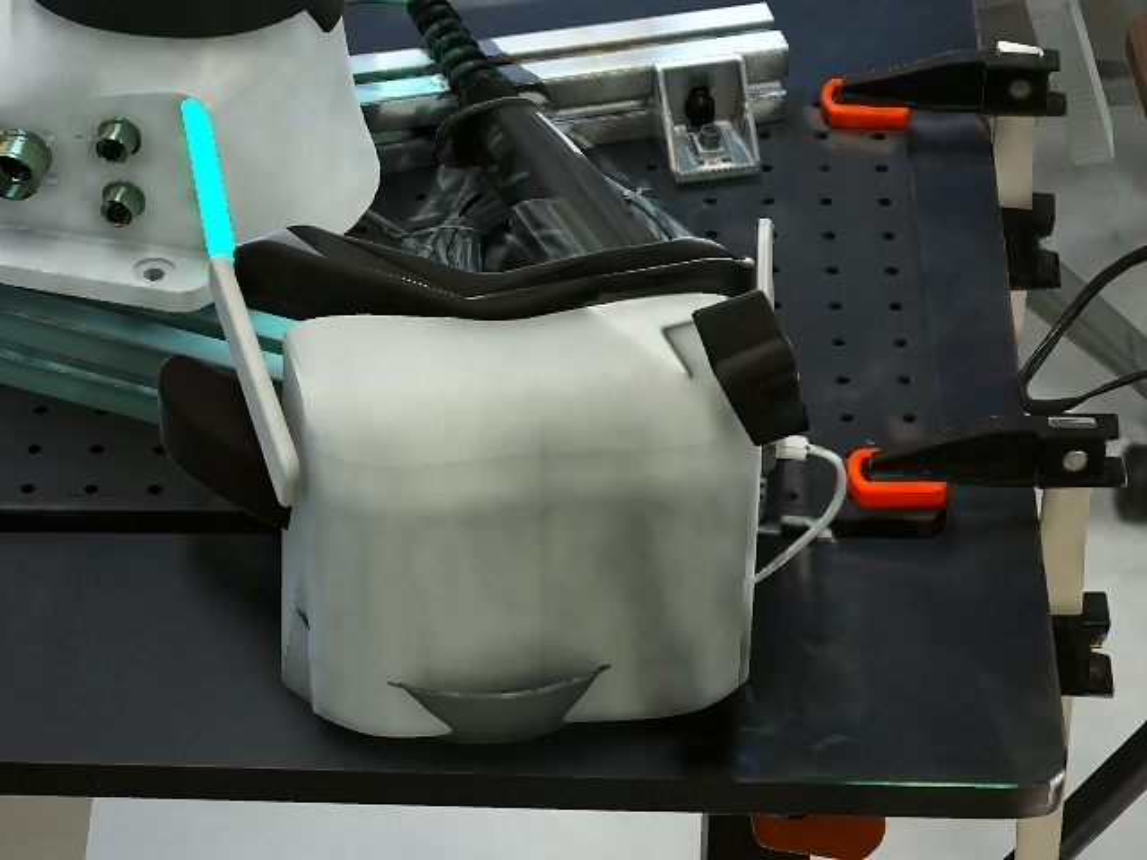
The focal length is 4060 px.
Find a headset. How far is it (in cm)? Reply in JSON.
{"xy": [509, 477], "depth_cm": 142.9}
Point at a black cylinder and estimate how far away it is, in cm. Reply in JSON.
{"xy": [502, 128], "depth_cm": 170.9}
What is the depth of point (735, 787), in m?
1.50
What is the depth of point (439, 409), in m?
1.43
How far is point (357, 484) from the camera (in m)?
1.43
